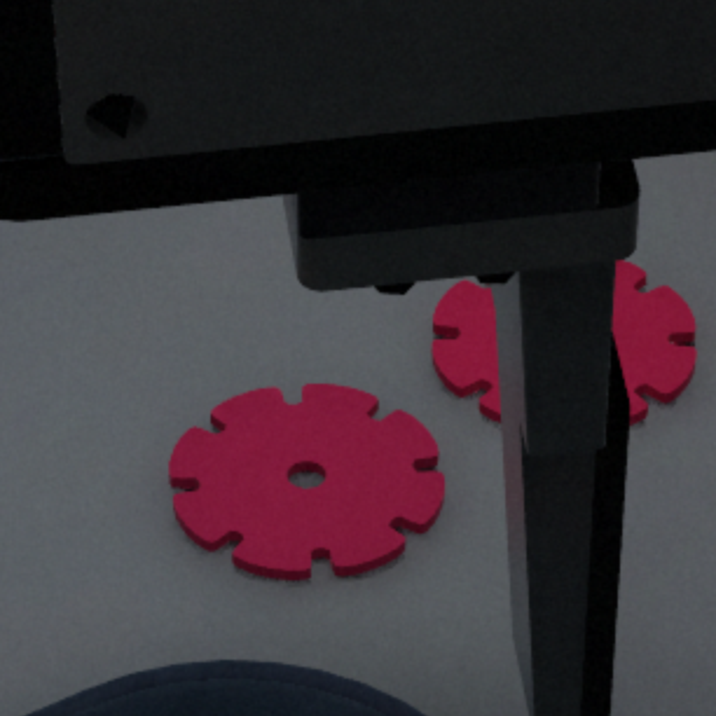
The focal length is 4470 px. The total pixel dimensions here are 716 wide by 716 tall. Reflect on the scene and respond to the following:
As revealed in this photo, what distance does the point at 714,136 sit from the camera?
1.110 ft

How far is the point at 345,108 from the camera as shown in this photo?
0.331m

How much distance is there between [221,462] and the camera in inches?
21.32

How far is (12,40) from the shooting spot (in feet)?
1.052

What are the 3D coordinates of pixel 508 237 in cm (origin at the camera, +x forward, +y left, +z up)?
(34.8, -1.2, 0.9)

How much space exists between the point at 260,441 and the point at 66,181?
21.4 cm

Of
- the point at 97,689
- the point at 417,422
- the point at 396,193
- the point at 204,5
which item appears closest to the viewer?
the point at 204,5

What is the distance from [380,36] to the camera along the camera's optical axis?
0.326m

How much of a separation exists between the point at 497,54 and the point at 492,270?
0.086 feet

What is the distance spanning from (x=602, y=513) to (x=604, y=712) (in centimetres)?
2.9

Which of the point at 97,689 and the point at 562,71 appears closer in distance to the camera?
the point at 562,71

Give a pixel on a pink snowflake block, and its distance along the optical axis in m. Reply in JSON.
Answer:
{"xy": [235, 483], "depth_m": 0.539}

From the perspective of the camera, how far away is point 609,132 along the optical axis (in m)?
0.336

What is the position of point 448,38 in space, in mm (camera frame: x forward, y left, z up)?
(327, -7, 23)

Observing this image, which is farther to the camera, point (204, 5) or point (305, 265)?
point (305, 265)

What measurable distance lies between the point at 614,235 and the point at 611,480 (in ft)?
0.151

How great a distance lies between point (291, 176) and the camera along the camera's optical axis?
1.099 feet

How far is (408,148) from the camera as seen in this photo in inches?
13.17
